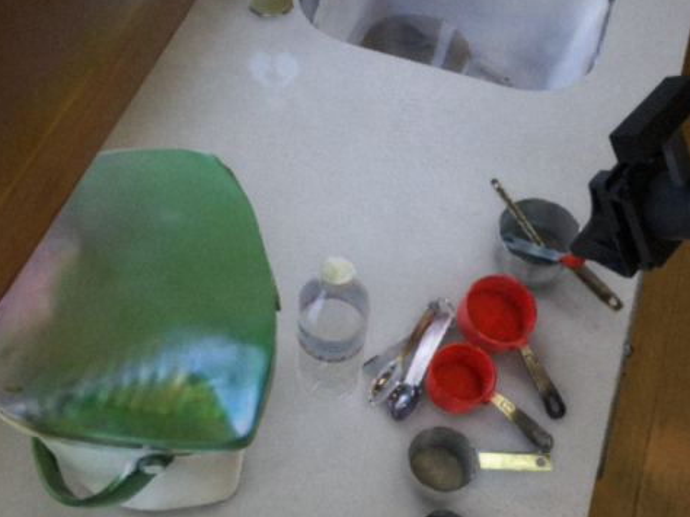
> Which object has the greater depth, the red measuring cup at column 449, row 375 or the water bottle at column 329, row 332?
The red measuring cup.
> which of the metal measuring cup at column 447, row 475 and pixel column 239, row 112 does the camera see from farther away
Pixel column 239, row 112.
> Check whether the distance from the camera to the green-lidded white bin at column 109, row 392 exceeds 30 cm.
Yes.
